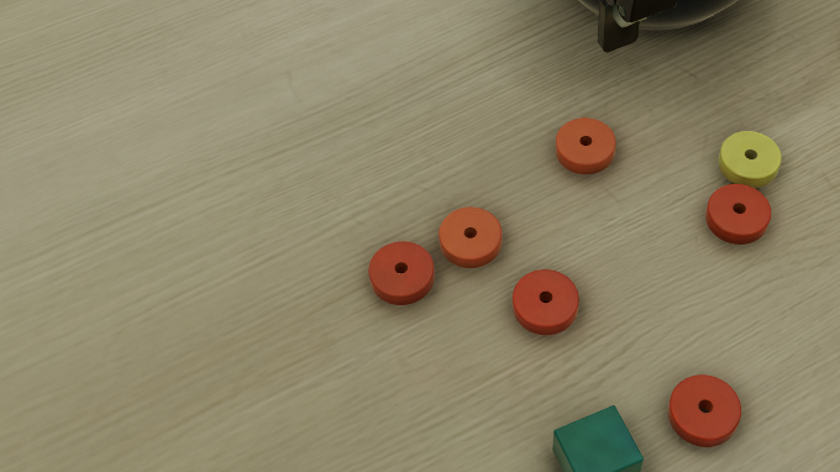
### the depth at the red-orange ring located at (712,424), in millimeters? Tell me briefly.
Roughly 572 mm.

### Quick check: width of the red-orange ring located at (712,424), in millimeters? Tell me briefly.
That'd be about 37 mm.

